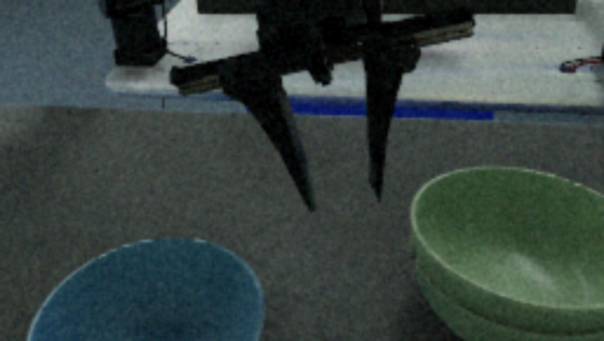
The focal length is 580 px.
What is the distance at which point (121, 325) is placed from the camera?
0.379m

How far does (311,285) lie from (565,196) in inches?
7.10

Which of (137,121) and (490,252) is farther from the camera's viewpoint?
(137,121)

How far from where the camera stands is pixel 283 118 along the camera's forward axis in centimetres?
31.3

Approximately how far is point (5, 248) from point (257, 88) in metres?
0.297

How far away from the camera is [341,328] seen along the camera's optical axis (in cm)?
38.8

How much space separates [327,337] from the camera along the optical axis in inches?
15.05

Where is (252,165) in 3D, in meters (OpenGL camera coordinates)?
(-0.050, 0.006, -0.552)

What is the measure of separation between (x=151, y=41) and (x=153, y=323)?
0.465 meters

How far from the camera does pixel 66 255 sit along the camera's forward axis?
45.7 cm

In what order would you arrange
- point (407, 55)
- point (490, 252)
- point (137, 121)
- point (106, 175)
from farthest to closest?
point (137, 121), point (106, 175), point (490, 252), point (407, 55)

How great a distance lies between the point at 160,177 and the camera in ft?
1.780

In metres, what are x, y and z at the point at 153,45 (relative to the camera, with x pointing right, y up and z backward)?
(-0.202, 0.168, -0.753)

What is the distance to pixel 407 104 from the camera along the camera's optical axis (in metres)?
0.658

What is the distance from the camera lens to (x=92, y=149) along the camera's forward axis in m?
0.592

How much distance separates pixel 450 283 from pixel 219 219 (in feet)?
0.722

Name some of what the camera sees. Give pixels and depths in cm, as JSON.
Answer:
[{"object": "green bowl", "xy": [478, 335], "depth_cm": 33.2}]

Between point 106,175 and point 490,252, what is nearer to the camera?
point 490,252
